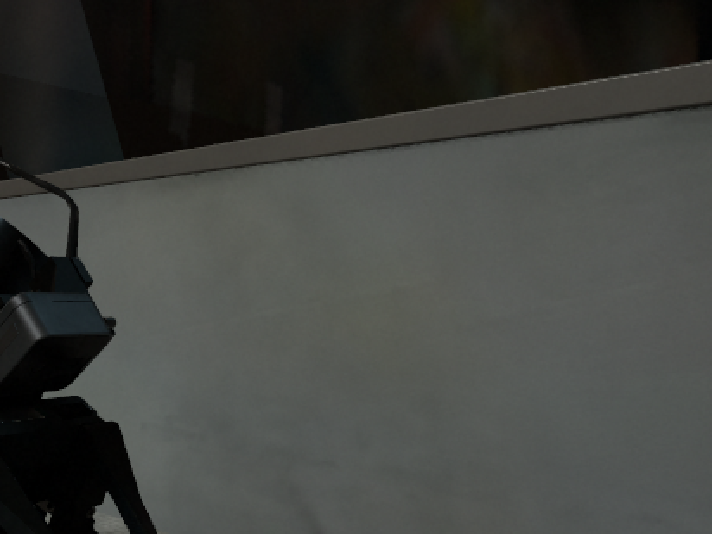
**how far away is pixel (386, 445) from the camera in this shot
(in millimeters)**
Looks like 578 millimetres.

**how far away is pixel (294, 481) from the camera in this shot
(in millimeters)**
Looks like 624 millimetres.

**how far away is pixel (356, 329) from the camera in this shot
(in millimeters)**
Looks like 598 millimetres.

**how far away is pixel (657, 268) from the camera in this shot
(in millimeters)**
Looks like 484 millimetres.

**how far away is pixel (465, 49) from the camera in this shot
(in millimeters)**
Looks like 600 millimetres.

